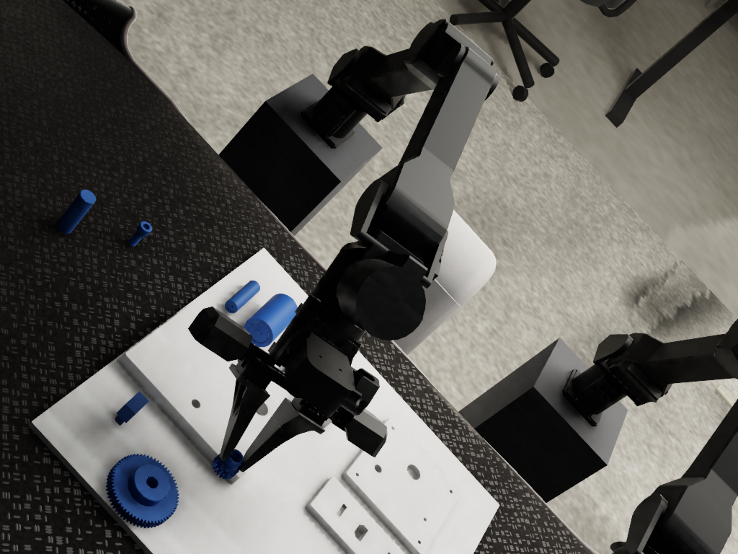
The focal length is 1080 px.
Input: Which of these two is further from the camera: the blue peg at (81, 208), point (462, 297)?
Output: Point (462, 297)
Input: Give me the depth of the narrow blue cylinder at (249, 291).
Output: 110.1 centimeters
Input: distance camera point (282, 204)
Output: 142.3 centimeters
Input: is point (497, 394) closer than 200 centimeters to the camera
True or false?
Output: True
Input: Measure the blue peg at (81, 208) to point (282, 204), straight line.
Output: 45.9 centimeters
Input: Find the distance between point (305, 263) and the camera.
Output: 122.8 centimeters
